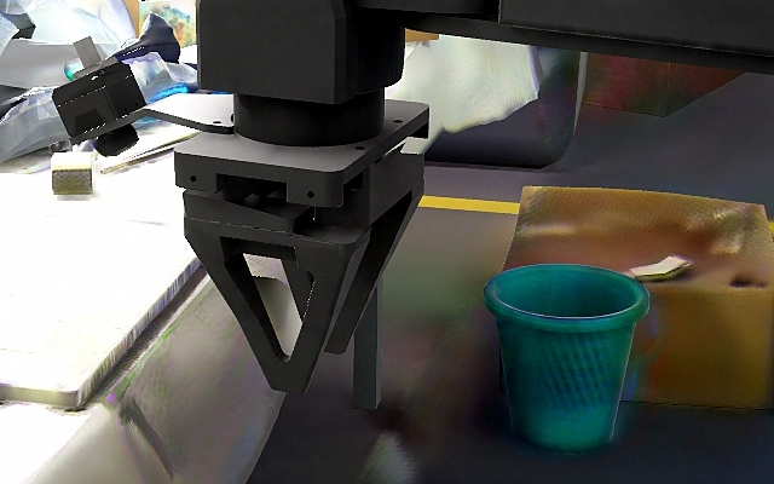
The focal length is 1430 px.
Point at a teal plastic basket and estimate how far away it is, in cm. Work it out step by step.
Location: (571, 305)
Endpoints: (566, 263), (566, 453)
Size in the image = 453 - 263 = 190 px
Actual size ~ 32.1 cm
Depth = focal length * actual size / size in the image = 1430 * 32.1 / 190 = 241.6 cm
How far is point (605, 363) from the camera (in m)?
2.237
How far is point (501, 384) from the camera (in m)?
2.506
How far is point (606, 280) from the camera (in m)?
2.376
